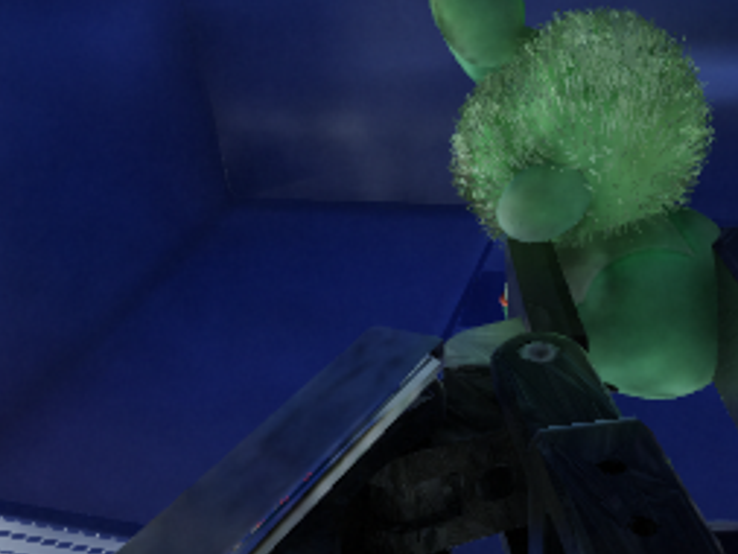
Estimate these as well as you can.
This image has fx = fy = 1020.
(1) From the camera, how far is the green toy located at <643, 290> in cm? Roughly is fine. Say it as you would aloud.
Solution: fifteen centimetres
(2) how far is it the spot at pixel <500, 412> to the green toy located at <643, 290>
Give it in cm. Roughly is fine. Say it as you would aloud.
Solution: four centimetres
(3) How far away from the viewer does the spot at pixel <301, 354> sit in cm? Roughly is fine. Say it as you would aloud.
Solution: twenty-five centimetres
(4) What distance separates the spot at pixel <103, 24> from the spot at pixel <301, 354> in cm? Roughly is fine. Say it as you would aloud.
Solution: ten centimetres
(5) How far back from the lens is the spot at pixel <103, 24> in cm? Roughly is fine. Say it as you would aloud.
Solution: twenty-seven centimetres
